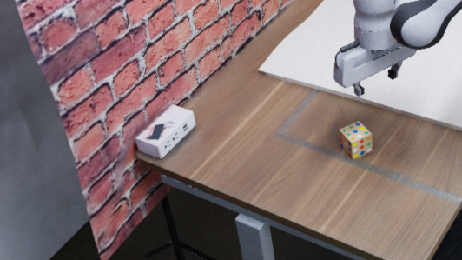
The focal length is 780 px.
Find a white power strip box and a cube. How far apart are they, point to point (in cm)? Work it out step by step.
White power strip box: pixel (153, 138), depth ≈ 182.8 cm
Cube: pixel (355, 146), depth ≈ 175.5 cm
Difference in the image plane ≈ 46.6 cm
Depth difference = 182.8 - 175.5 = 7.3 cm
Distance = √(difference in the image plane² + depth difference²) = √(46.6² + 7.3²) = 47.2 cm
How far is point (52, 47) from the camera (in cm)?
156.7
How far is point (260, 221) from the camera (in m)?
1.728
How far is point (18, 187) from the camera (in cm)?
256.0
